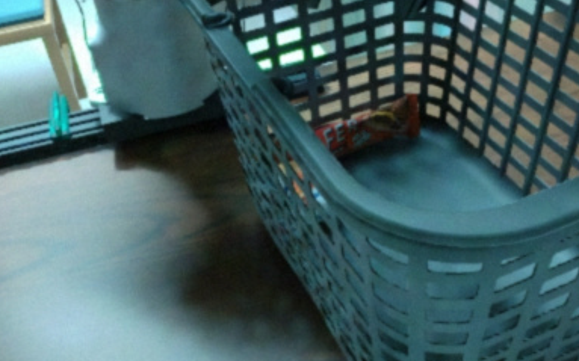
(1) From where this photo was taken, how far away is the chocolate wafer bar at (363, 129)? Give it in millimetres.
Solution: 725
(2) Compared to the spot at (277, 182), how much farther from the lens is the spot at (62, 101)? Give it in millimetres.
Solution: 376
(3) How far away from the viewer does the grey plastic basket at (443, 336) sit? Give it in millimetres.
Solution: 541
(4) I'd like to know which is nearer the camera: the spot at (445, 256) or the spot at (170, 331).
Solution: spot at (445, 256)
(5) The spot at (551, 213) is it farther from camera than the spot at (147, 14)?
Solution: Nope
